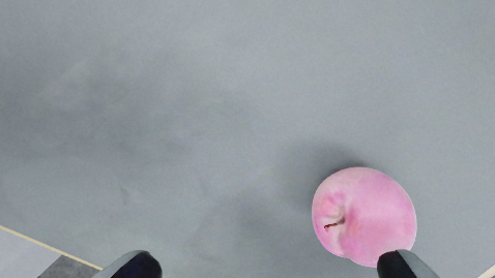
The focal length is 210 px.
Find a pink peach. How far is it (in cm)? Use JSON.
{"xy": [356, 221], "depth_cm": 14.7}
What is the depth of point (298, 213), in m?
0.225
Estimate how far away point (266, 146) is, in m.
0.201
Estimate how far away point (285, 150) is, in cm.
20.2
